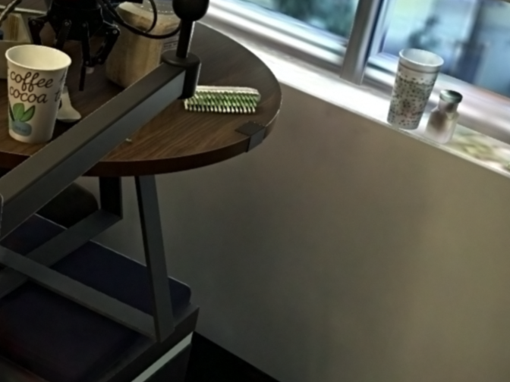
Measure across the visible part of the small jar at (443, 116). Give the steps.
Real size ≈ 10.7 cm
Opposite edges: (435, 141), (452, 91)
Size in pixels = √((452 − 435)² + (141 − 91)²) = 53 px
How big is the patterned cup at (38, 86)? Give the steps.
Real size ≈ 13.5 cm
Opposite edges: (38, 45), (38, 143)
Size in pixels = 143 − 45 = 98 px
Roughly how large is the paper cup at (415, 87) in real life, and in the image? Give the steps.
Real size ≈ 16.7 cm
Opposite edges: (408, 129), (423, 50)
Size in pixels = √((423 − 408)² + (129 − 50)²) = 80 px
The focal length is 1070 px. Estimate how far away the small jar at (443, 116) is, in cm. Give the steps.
Distance = focal length × real size / size in pixels = 1070 × 10.7 / 53 = 216.0 cm
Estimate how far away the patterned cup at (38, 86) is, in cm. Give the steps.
Distance = focal length × real size / size in pixels = 1070 × 13.5 / 98 = 147.4 cm
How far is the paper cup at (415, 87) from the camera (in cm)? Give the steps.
Distance = focal length × real size / size in pixels = 1070 × 16.7 / 80 = 223.4 cm
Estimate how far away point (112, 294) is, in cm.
194.6
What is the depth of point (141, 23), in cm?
162.2
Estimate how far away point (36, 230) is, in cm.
211.2
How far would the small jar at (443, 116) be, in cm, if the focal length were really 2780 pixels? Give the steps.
Distance = focal length × real size / size in pixels = 2780 × 10.7 / 53 = 561.2 cm
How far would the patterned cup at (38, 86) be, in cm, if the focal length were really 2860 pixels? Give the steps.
Distance = focal length × real size / size in pixels = 2860 × 13.5 / 98 = 394.0 cm
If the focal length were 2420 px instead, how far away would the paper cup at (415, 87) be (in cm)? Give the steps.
Distance = focal length × real size / size in pixels = 2420 × 16.7 / 80 = 505.2 cm
